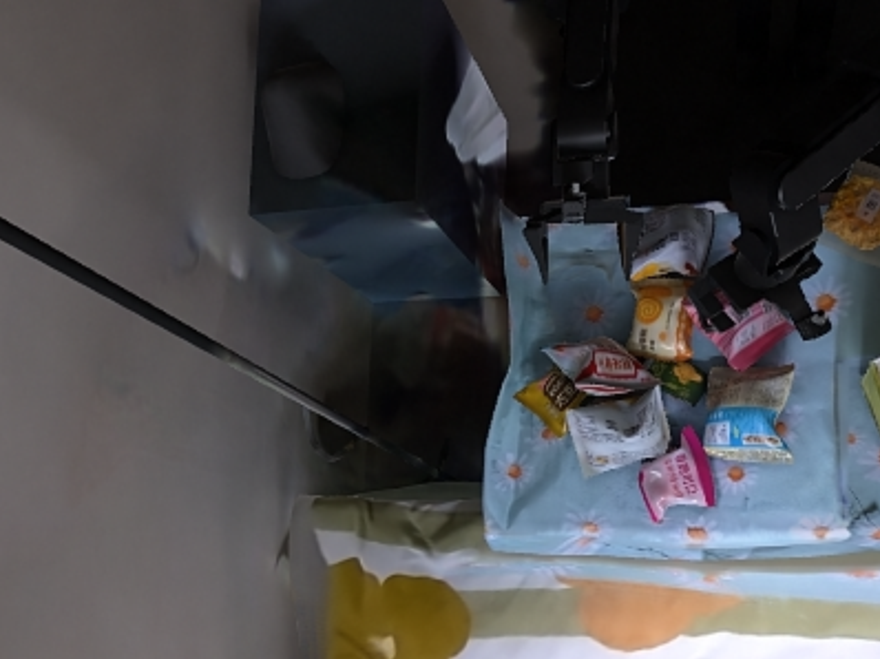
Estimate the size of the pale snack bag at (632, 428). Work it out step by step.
Physical size ≈ 12.0 cm
Edges: (575, 445), (667, 419)
Size in the image = √((667 - 575)² + (445 - 419)²) = 96 px
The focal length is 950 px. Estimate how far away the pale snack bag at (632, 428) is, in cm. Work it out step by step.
Depth = focal length · physical size / size in the image = 950 · 12.0 / 96 = 118.8 cm
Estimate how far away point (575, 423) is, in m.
1.228
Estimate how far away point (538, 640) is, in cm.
143.7
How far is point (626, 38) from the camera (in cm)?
182.1
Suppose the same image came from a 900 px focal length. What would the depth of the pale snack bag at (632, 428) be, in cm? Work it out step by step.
Depth = focal length · physical size / size in the image = 900 · 12.0 / 96 = 112.5 cm
